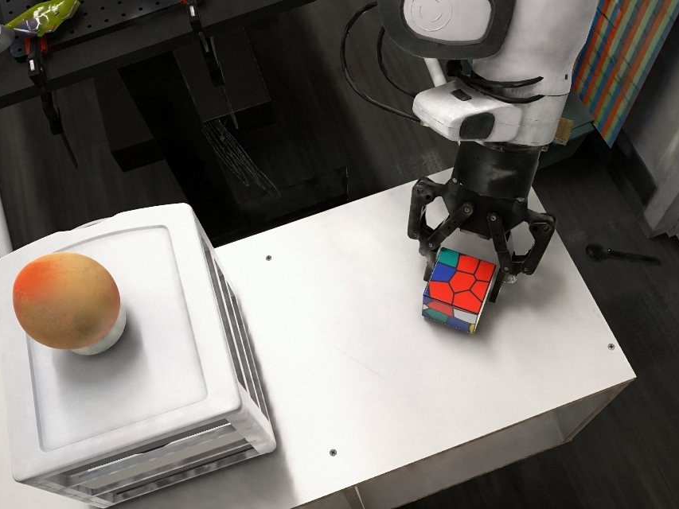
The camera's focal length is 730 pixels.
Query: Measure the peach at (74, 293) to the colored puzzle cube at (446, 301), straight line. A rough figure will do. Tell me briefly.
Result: My estimate is 35 centimetres.
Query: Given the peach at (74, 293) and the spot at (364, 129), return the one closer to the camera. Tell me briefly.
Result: The peach at (74, 293) is in front.
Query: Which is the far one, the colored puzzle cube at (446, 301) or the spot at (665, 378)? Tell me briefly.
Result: The spot at (665, 378).
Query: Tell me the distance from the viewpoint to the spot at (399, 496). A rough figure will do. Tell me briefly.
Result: Roughly 97 centimetres.
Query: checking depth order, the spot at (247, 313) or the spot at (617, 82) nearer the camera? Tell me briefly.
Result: It's the spot at (247, 313).
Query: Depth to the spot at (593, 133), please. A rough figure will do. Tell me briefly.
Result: I'd estimate 178 centimetres.
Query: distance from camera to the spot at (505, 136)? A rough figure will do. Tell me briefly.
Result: It's about 62 centimetres away.
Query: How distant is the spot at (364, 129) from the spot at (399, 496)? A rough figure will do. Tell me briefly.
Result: About 112 centimetres apart.
